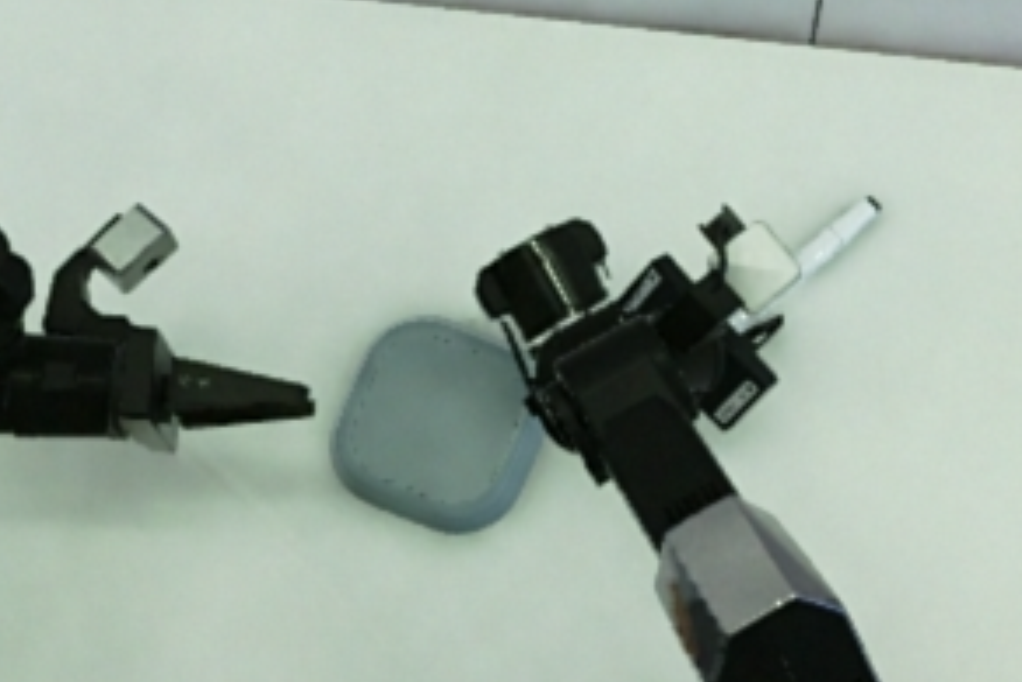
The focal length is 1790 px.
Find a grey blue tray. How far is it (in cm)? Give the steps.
Pixel: (418, 428)
Edge pixels: (403, 517), (479, 329)
Apparent size = √((479 − 403)² + (517 − 329)²) = 203 px
Physical size ≈ 13.0 cm
Distance from the camera = focal length × physical size / apparent size = 1790 × 13.0 / 203 = 114.6 cm
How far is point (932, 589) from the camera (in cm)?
113.1
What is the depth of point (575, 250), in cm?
100.3
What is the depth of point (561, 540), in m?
1.14
